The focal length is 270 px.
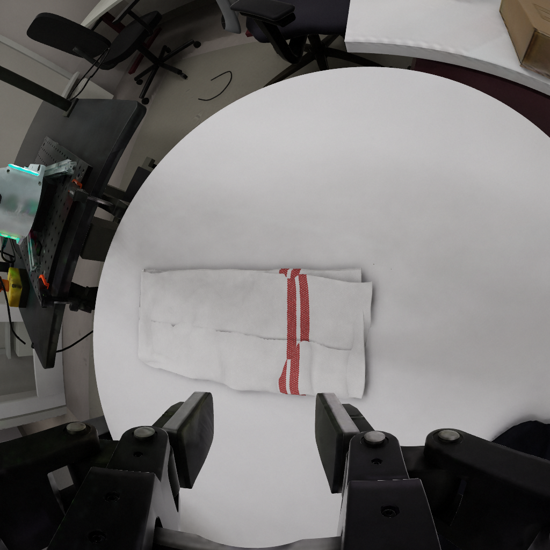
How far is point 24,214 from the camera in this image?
1.180 feet

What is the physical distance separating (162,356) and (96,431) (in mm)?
334

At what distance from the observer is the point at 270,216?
1.032 ft

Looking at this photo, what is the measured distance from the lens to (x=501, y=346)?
20.8 cm

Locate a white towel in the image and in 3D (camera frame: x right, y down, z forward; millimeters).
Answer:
(318, 322), at (46, 50, 276)

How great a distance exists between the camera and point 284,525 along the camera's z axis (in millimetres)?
272

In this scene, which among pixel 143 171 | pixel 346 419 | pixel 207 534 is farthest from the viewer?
pixel 143 171

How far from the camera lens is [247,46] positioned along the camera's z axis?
4.242ft

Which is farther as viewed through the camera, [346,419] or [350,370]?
[350,370]

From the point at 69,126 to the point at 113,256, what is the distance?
429 millimetres

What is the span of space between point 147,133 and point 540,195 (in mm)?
1964

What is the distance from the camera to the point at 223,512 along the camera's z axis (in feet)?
1.009

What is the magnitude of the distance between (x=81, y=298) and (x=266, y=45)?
66.83 inches

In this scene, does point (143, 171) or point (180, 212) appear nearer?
point (180, 212)

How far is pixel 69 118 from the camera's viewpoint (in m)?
0.491

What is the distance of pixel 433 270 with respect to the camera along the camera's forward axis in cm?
24.5

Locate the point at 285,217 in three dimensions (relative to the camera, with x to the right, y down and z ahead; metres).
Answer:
(0.012, -0.066, 0.308)

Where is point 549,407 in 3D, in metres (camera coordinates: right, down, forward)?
(0.324, 0.157, 0.170)
